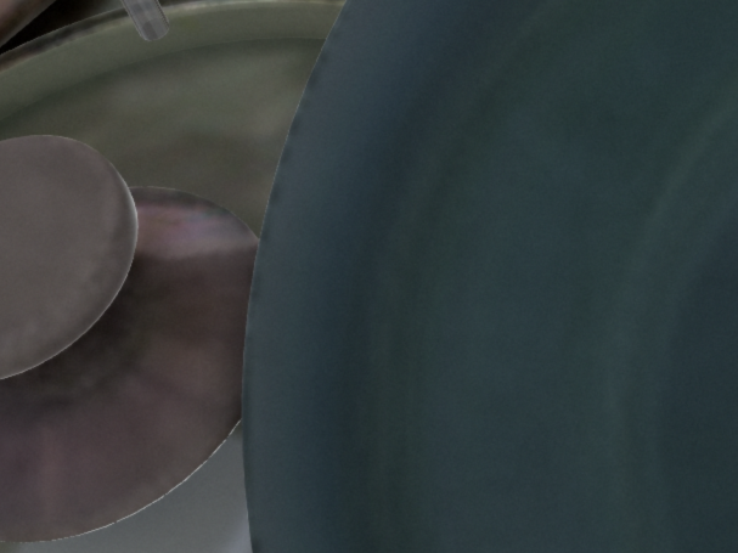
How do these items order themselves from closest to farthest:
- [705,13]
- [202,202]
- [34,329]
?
1. [705,13]
2. [34,329]
3. [202,202]

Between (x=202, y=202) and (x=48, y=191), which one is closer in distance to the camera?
(x=48, y=191)

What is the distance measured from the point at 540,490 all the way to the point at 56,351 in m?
0.069

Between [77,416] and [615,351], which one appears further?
[77,416]

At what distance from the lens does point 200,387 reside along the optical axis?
210mm

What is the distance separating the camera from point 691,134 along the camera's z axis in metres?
0.163

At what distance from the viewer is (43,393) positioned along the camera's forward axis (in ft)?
0.700

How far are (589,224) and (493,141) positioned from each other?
1.5 centimetres

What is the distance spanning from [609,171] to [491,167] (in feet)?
0.046

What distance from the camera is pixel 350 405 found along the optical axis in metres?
0.176

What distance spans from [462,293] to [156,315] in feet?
0.208

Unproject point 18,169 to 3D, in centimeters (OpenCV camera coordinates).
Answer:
(-5.1, -1.6, 21.0)

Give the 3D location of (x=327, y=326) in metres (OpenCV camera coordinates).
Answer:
(-0.005, 0.006, 0.176)

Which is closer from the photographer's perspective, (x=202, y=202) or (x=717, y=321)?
(x=717, y=321)

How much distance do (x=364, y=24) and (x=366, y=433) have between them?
5.0cm

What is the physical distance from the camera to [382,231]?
173mm

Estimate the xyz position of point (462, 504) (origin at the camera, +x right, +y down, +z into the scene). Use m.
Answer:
(0.012, 0.028, 0.173)

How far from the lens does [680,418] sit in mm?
167

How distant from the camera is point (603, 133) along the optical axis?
0.165 m

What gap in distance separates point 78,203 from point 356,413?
2.15 inches

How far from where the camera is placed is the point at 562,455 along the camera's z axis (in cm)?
17.2

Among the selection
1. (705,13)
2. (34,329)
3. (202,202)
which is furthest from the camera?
(202,202)

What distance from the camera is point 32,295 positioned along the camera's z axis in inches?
7.63
